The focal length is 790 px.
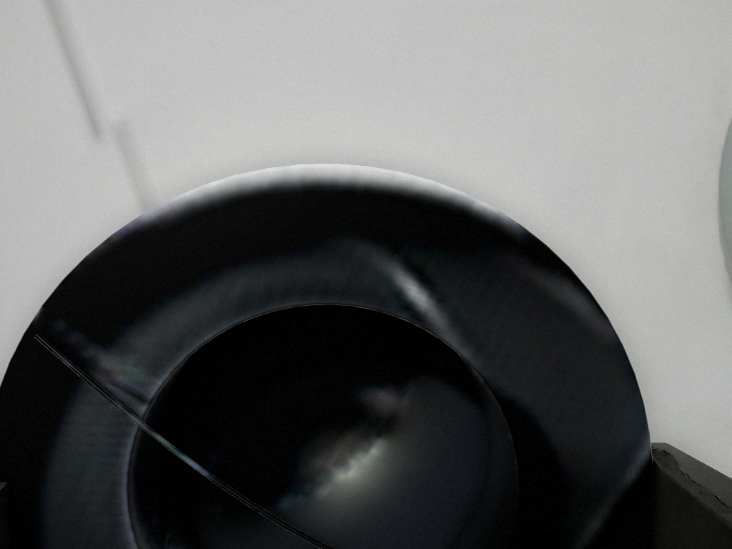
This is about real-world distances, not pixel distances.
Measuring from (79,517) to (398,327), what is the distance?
44 mm

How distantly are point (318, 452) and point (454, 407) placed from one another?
0.063 ft

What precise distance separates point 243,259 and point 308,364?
0.077 ft

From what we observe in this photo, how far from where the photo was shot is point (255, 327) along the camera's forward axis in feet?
0.337

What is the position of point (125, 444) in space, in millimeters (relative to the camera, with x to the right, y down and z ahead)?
(-26, 19, 86)

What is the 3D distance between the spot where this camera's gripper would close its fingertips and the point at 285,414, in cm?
1.2

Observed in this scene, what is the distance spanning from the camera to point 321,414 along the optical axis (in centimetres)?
10.4

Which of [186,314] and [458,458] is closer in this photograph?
[186,314]

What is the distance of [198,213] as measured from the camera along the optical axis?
85 millimetres

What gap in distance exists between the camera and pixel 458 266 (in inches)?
3.41

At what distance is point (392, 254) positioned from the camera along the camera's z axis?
0.086 m

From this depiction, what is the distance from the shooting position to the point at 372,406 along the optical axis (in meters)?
0.104

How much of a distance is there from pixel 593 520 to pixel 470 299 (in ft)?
0.096

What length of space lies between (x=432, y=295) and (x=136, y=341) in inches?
1.29

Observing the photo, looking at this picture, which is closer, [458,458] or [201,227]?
[201,227]

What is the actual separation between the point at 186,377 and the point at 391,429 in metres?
0.028

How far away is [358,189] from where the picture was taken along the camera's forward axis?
0.085m

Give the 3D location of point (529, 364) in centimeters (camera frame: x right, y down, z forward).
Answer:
(1.8, 1.0, 8.8)

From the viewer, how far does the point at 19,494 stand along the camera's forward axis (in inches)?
3.39

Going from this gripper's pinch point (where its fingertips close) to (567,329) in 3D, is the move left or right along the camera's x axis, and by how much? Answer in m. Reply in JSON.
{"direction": "right", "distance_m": 0.026}

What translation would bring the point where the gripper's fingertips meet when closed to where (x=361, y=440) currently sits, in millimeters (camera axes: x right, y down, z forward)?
(3, -5, 7)

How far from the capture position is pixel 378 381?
104mm

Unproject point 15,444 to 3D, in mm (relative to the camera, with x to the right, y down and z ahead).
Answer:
(-38, 19, 86)

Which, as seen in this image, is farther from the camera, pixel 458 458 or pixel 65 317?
pixel 458 458
